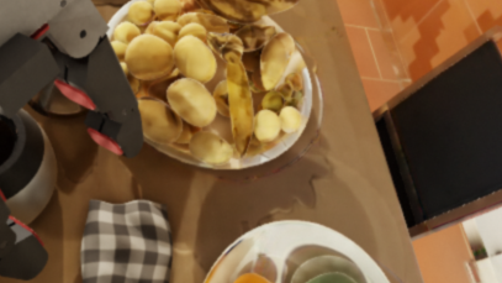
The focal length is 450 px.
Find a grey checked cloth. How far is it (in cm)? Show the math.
Location: (138, 242)
Edge pixels: (80, 260), (172, 260)
Apparent span = 172 - 80 = 92 px
True span: about 10.2 cm
Depth = focal length * true span / apparent span = 450 * 10.2 / 92 = 49.9 cm
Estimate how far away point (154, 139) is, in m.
0.545
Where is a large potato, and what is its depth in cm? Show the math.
Location: (147, 53)
Edge pixels: (124, 57), (172, 57)
Apparent span = 172 - 124 = 48 px
True span: about 6.0 cm
Depth = focal length * true span / apparent span = 450 * 6.0 / 48 = 56.2 cm
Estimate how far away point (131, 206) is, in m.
0.537
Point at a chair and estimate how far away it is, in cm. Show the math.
Location: (453, 146)
Edge pixels: (441, 63), (496, 208)
Apparent span = sqrt((496 - 441)^2 + (208 - 63)^2) = 155 px
True span: about 31.6 cm
Depth = focal length * true span / apparent span = 450 * 31.6 / 155 = 91.7 cm
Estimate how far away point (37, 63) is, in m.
0.250
